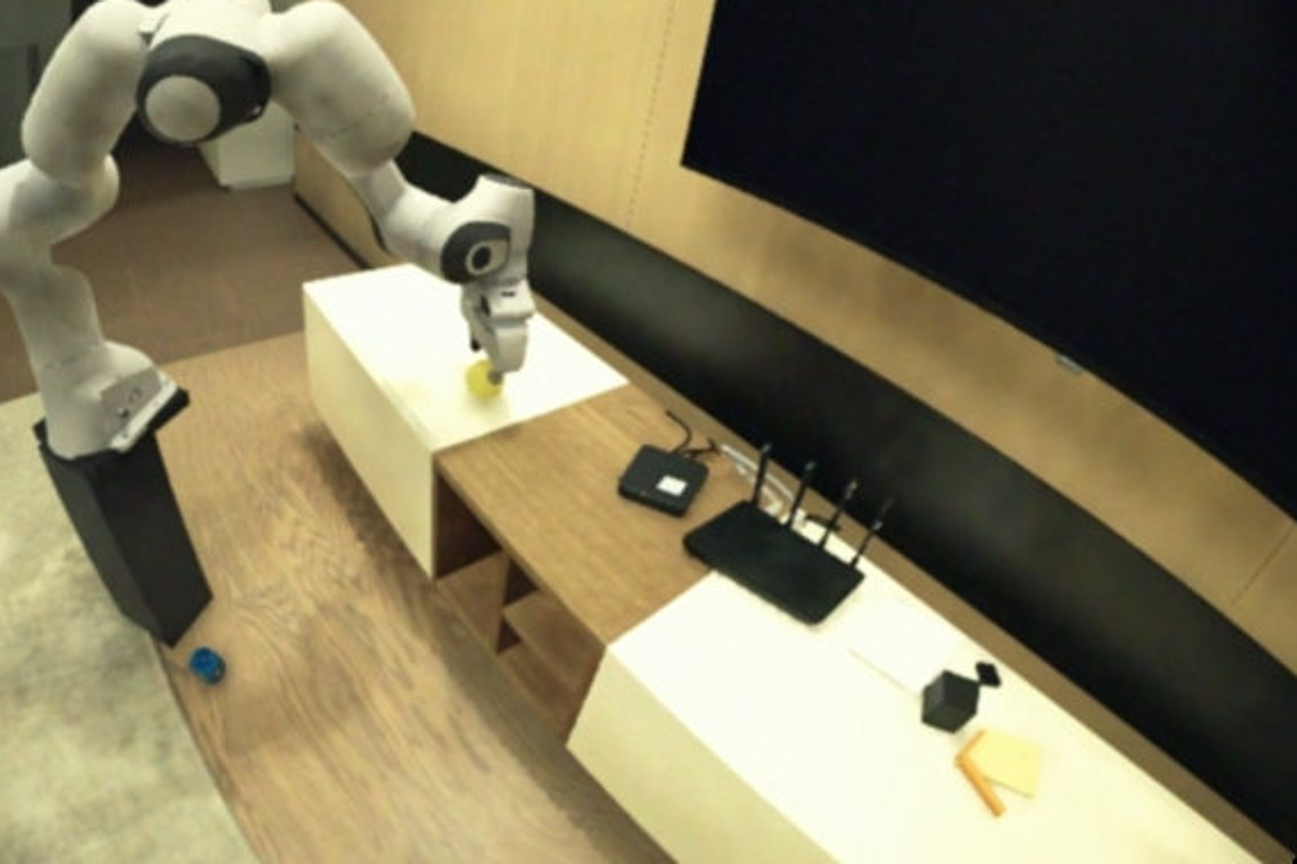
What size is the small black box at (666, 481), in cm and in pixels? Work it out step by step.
Physical size ≈ 10.5 cm
Endpoints: (626, 467), (697, 493)
Size in pixels = sqrt((697 - 626)^2 + (493 - 467)^2) = 76 px
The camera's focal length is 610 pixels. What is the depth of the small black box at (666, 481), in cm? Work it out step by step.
Distance from the camera = focal length * physical size / size in pixels = 610 * 10.5 / 76 = 84.3 cm
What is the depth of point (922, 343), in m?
0.748
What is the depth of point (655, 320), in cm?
112.6
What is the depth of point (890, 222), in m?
0.631
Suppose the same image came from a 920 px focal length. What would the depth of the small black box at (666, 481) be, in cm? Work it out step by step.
Distance from the camera = focal length * physical size / size in pixels = 920 * 10.5 / 76 = 127.1 cm
